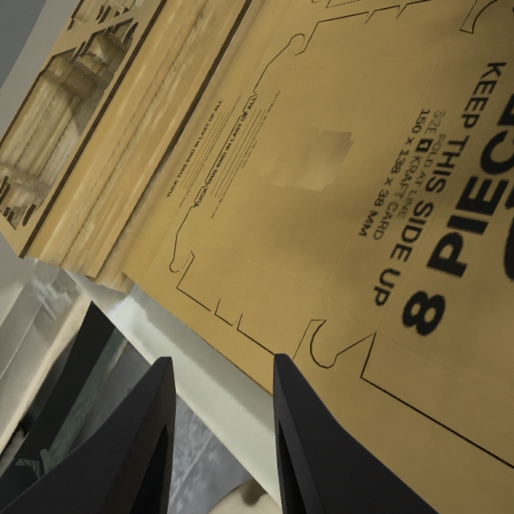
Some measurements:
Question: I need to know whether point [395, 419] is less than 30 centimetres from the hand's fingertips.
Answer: yes

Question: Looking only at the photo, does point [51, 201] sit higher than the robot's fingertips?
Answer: yes

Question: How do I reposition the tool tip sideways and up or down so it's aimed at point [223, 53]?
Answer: left by 0.5 centimetres / up by 1.2 centimetres

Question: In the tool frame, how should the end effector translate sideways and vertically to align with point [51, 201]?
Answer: left by 15.4 centimetres / down by 8.7 centimetres

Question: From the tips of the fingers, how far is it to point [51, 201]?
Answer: 34.6 centimetres

